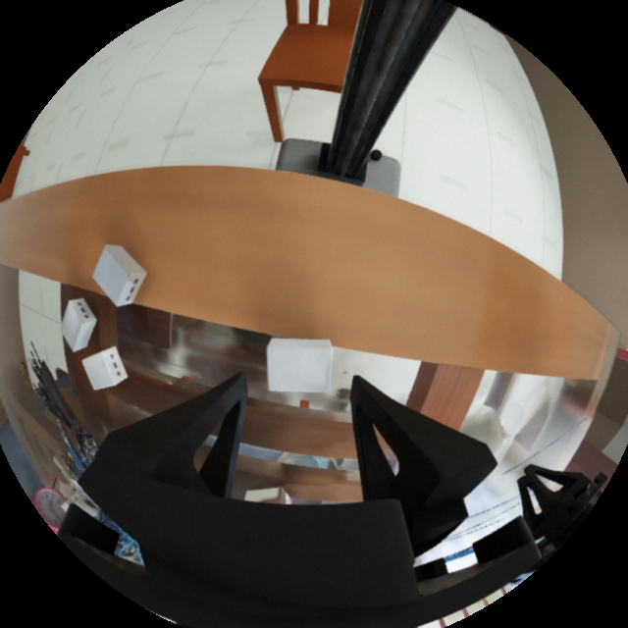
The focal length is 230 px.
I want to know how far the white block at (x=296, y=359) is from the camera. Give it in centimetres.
From the lens, the white block at (x=296, y=359) is about 11.4 centimeters away.
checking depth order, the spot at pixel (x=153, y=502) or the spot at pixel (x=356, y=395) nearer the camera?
Comparing the spot at pixel (x=153, y=502) with the spot at pixel (x=356, y=395), the nearer to the camera is the spot at pixel (x=153, y=502).
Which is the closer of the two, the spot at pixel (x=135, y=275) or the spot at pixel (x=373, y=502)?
Looking at the spot at pixel (x=135, y=275) and the spot at pixel (x=373, y=502), the camera sits closer to the spot at pixel (x=373, y=502).
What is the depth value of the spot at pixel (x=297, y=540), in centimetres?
The distance from the camera to the spot at pixel (x=297, y=540) is 2.6 centimeters.
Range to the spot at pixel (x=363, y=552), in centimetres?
Along the camera's viewing axis, the spot at pixel (x=363, y=552) is 2.3 centimeters out.
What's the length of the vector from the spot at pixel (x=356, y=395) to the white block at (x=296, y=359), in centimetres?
The spot at pixel (x=356, y=395) and the white block at (x=296, y=359) are 3.4 centimeters apart.
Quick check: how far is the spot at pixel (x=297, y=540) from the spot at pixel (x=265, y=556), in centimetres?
The distance separating the spot at pixel (x=297, y=540) and the spot at pixel (x=265, y=556) is roughly 0.6 centimeters.
